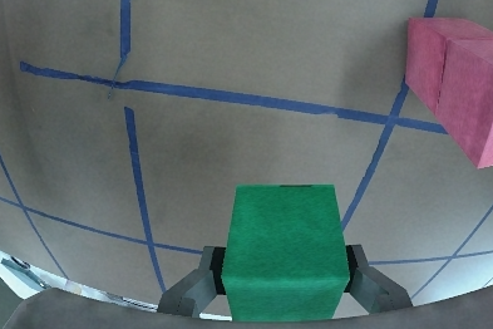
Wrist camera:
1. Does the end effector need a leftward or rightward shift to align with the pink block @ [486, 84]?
Right
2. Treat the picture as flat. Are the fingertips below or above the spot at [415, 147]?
Below
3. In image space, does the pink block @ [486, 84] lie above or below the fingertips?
Above
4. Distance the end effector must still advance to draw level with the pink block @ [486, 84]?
0.021 metres
